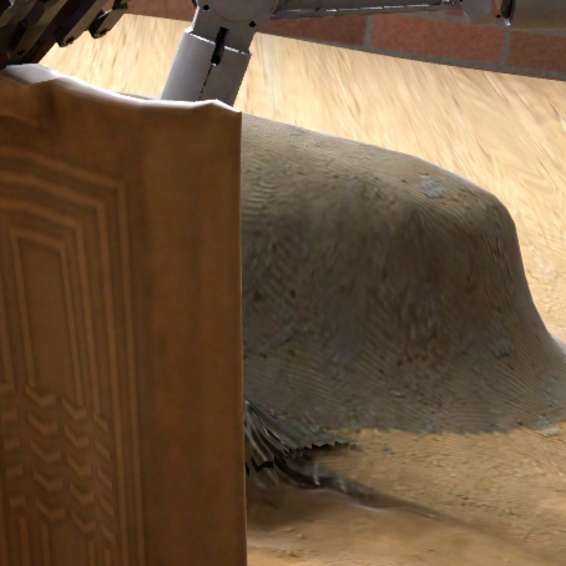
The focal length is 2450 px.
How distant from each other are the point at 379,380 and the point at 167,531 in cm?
92.6

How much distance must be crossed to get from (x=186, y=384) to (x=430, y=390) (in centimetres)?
95.9

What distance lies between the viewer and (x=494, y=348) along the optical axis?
197.1 cm

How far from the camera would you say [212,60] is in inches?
53.67

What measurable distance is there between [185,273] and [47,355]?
9.1 cm

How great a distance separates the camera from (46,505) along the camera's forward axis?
1036mm

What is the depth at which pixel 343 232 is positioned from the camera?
6.336ft

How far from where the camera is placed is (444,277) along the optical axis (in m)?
1.962

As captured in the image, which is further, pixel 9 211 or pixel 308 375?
pixel 308 375

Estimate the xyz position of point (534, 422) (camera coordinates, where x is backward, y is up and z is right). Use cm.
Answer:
(-193.4, -11.0, 19.9)

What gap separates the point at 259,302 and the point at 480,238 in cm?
21.3

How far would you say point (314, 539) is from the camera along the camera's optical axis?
5.590 ft

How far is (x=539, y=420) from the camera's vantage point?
6.360 ft

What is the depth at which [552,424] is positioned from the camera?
6.374 feet

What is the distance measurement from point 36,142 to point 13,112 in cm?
1.6

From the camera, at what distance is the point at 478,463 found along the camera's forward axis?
6.069 ft

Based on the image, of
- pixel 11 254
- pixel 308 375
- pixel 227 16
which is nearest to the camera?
pixel 11 254

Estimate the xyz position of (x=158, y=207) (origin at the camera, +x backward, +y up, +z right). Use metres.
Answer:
(-0.943, 0.029, -0.048)

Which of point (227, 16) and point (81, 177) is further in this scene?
point (227, 16)

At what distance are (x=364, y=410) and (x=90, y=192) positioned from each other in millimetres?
937

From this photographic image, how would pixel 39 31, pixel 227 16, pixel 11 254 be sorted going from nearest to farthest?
1. pixel 39 31
2. pixel 11 254
3. pixel 227 16

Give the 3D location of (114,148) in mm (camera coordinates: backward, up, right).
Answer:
(-943, 52, -65)

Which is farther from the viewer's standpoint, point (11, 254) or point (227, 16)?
point (227, 16)
